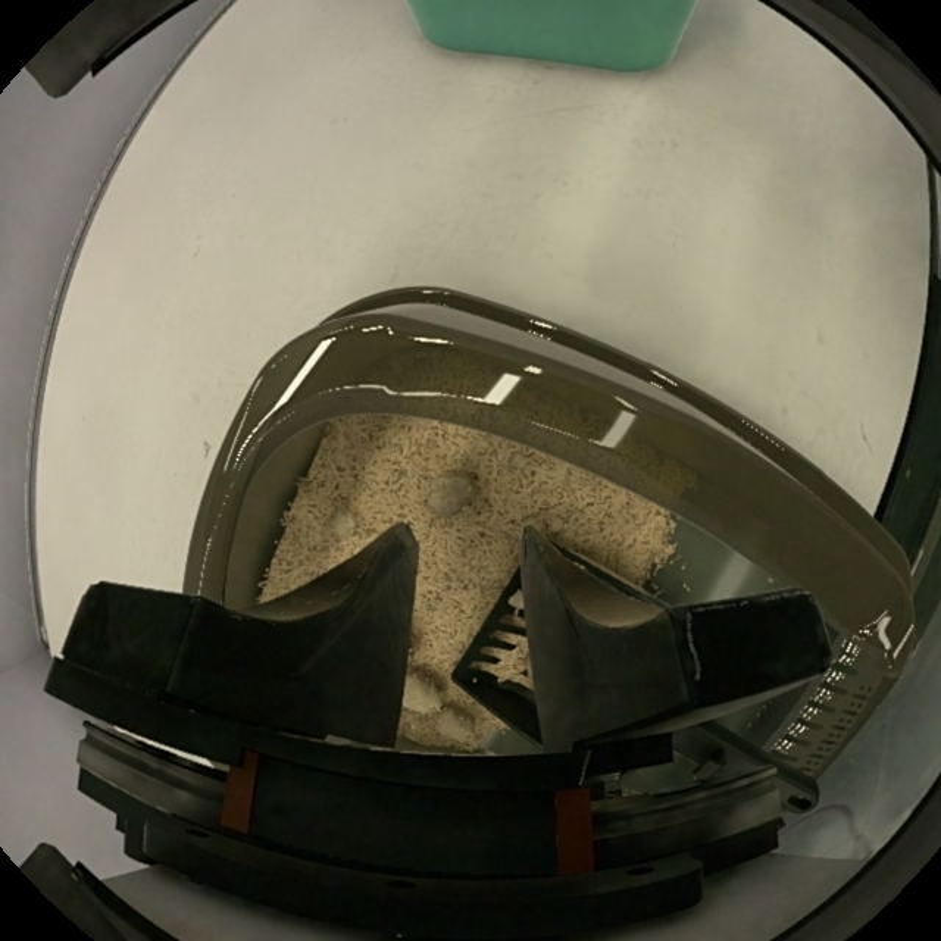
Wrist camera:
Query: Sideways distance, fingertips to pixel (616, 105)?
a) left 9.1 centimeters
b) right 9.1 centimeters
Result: b)
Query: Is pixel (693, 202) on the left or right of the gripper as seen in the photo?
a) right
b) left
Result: a)
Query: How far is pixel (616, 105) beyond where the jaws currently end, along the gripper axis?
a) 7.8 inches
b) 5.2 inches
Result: a)
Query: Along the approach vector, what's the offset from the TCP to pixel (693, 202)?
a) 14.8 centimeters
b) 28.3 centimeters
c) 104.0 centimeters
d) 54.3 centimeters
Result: a)
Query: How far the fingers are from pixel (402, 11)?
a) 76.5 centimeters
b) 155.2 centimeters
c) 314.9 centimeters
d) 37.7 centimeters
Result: d)
